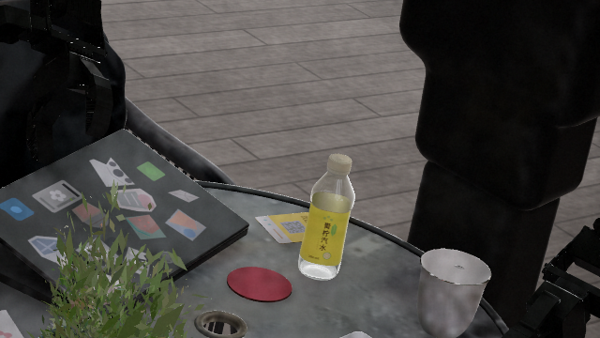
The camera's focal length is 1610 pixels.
Seen from the camera, the white mug near [459, 280] lies further off than the green plant near [107, 329] by about 47 centimeters.
The camera sees point [3, 36] at a depth of 212 centimeters.
The straight-line distance between the bottle near [326, 209] and point [436, 53] is 30 centimeters.
The range from the camera to point [483, 44] is 218 centimeters.
The distance from the red round coaster near [260, 291] to the green plant near [107, 329] is 49 centimeters.
Relative to the camera, point [132, 142] sits at a depth of 225 centimeters.
Point [463, 107] lies at roughly 226 centimeters from the camera.
